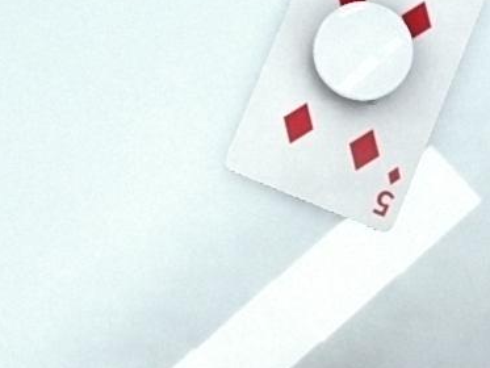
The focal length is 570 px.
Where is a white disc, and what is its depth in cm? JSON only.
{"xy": [376, 46], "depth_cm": 16.5}
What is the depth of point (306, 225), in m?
0.175
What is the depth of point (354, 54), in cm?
16.5
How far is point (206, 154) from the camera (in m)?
0.177
